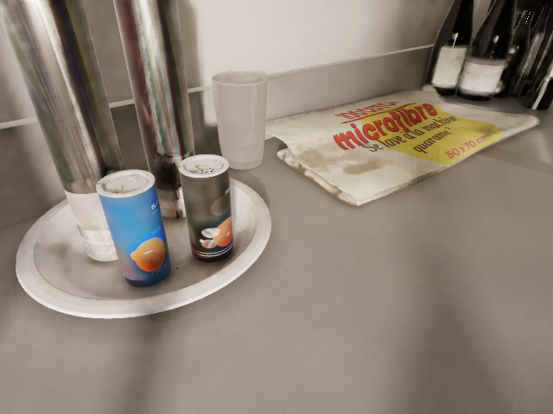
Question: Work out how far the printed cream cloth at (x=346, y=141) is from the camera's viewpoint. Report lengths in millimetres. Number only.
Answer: 527

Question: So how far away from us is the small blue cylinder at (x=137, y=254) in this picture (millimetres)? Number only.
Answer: 262

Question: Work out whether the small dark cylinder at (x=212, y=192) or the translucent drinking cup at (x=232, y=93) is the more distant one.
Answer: translucent drinking cup

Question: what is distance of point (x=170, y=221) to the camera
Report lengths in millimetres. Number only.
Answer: 363

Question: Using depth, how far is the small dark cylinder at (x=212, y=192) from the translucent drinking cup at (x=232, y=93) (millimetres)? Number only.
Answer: 188

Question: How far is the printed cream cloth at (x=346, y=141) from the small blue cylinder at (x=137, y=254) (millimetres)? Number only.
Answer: 369

